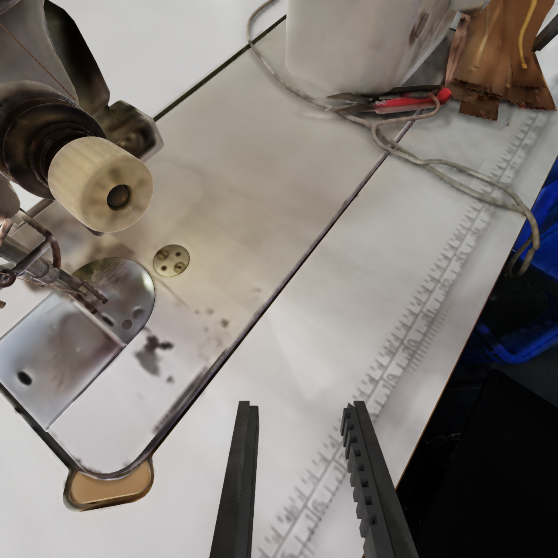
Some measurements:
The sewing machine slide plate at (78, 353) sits eighteen centimetres from the camera.
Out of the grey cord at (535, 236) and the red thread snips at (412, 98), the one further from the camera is the red thread snips.
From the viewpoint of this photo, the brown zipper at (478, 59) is twenty-seven centimetres away.
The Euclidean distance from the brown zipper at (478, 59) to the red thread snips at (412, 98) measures eight centimetres.
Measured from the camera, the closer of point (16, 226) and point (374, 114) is point (16, 226).
